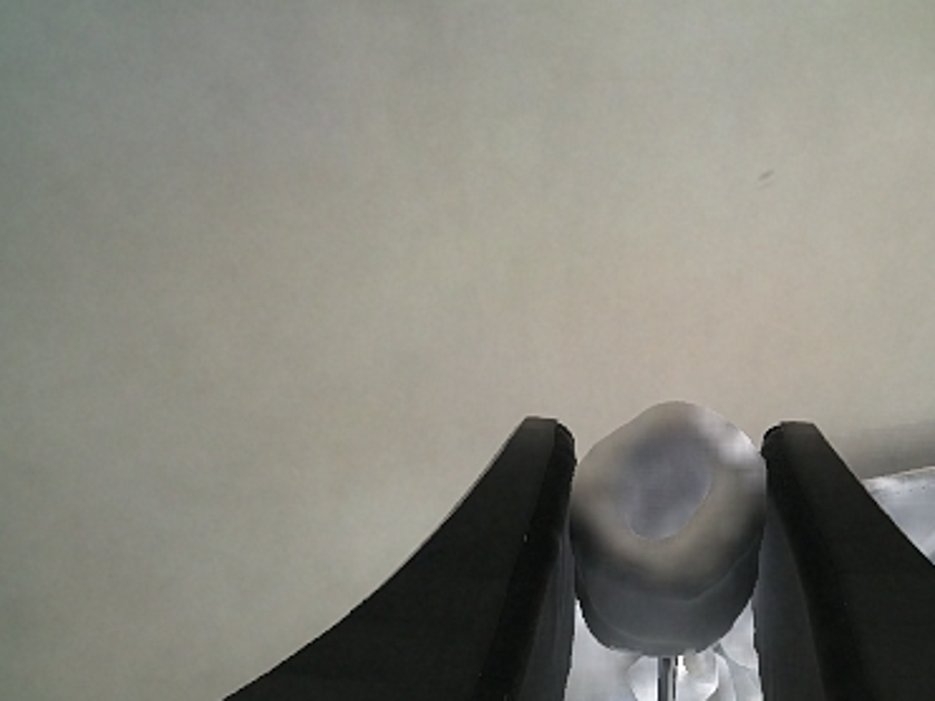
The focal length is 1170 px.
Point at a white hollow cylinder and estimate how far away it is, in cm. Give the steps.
Location: (694, 538)
Opposite edges: (569, 529), (763, 529)
Span in the image = 763 - 569 = 194 px
True span ≈ 1.7 cm
Distance = focal length · true span / span in the image = 1170 · 1.7 / 194 = 10.3 cm
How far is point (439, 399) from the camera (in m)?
0.208
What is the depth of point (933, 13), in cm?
18.0
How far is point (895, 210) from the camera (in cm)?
22.2
